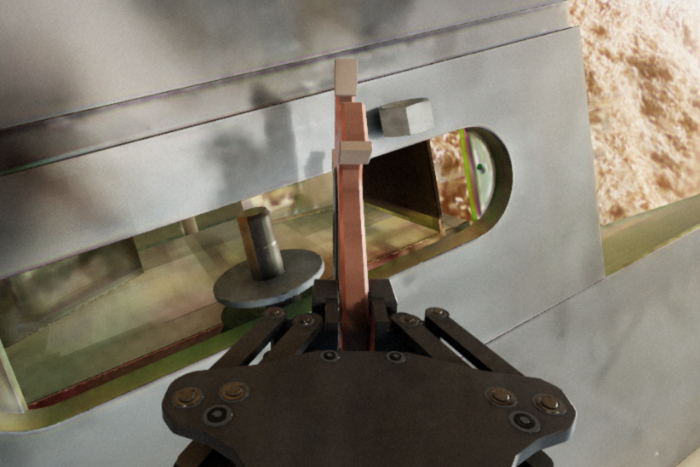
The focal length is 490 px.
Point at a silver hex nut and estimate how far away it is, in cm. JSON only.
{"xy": [397, 123], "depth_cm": 31.6}
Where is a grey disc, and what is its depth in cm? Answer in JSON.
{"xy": [226, 289], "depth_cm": 36.1}
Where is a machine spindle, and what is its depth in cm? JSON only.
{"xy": [263, 263], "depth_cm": 35.9}
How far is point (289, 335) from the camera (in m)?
0.14
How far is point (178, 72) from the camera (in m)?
0.28
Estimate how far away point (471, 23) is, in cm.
37.4
